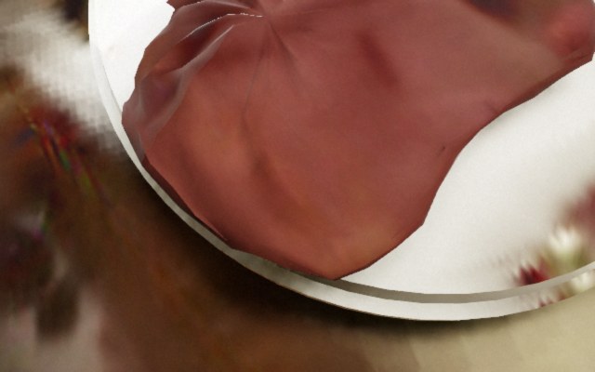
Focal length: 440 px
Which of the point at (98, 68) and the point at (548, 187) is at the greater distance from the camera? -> point at (98, 68)
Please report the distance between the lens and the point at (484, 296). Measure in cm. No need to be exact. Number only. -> 17
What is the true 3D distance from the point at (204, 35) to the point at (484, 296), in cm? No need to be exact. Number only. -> 15
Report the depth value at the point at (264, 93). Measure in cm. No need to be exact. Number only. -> 16
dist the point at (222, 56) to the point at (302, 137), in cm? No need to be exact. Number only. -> 5
